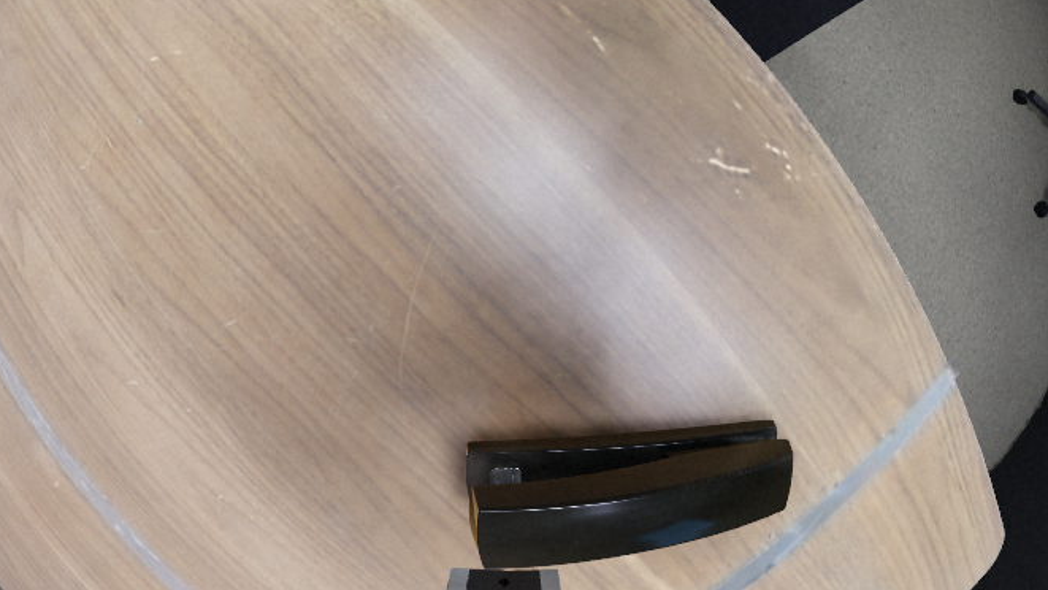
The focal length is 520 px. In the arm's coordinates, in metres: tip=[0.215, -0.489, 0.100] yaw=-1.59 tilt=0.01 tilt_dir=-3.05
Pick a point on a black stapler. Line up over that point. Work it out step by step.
Black stapler: at (557, 517)
Spot straight below the gripper: (509, 436)
Offset right in the image ≈ 0.019 m
Offset up in the image ≈ -0.011 m
Image right, in the arm's axes = (cos(yaw), sin(yaw)) = (cos(-1.59), sin(-1.59)) = (-0.019, -1.000)
Image up, in the arm's axes = (-sin(yaw), cos(yaw)) = (1.000, -0.019)
Move = offset right × image right + offset up × image up = 0.019 × (-0.019, -1.000) + (-0.011) × (1.000, -0.019) = (-0.011, -0.019) m
Goal = tip + move = (0.215, -0.489) + (-0.011, -0.019) = (0.204, -0.508) m
Distance to move = √((-0.011)² + (-0.019)²) = 0.022 m
Lined up before the move (within 0.02 m)? 0.022 ≥ 0.02, so no
